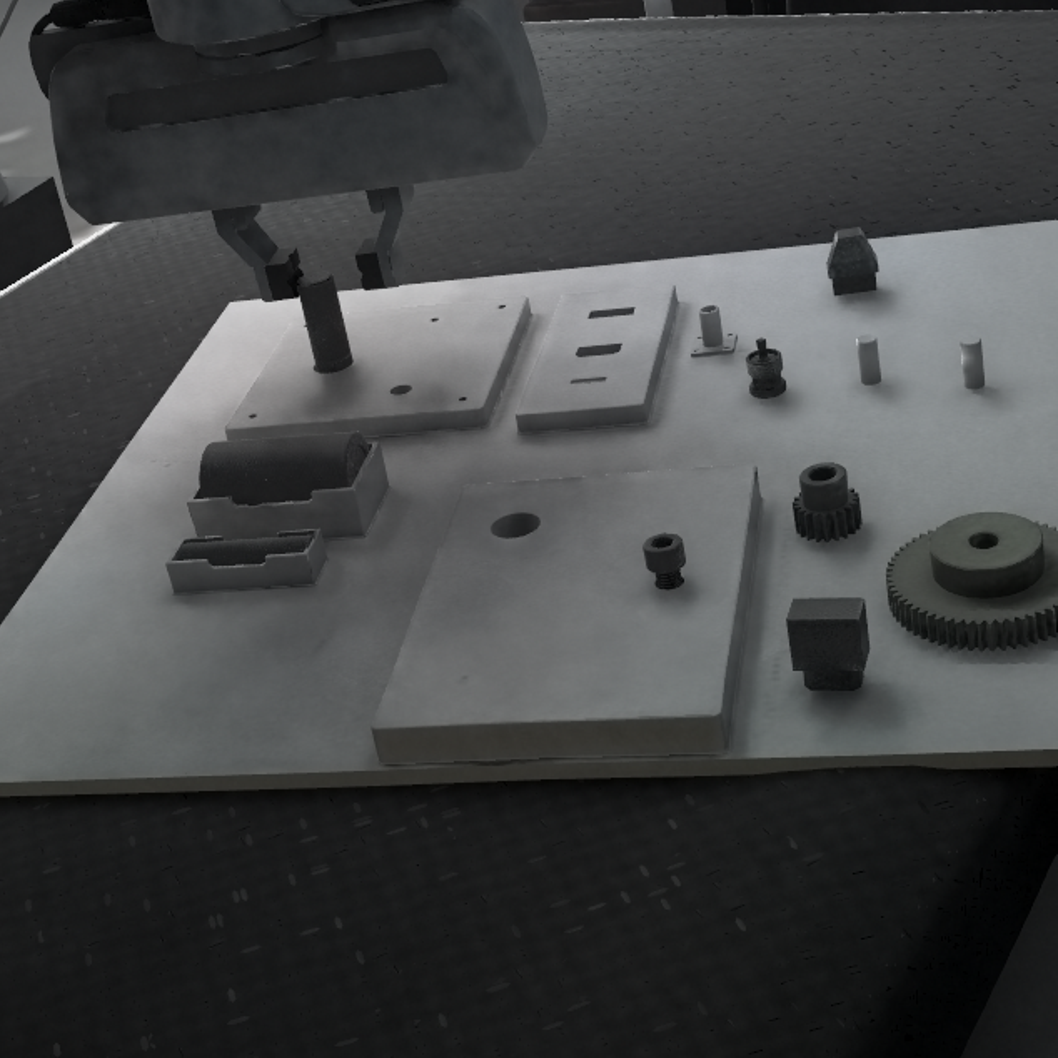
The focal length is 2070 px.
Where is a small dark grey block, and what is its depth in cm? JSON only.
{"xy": [848, 277], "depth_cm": 86.3}
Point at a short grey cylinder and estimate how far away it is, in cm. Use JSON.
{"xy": [317, 284], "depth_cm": 86.0}
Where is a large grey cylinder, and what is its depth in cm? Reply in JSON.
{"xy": [236, 463], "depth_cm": 76.3}
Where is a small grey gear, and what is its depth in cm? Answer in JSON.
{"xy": [830, 516], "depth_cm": 68.7}
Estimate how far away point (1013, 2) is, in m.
1.928
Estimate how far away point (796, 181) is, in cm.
101.5
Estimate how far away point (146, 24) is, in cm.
82.8
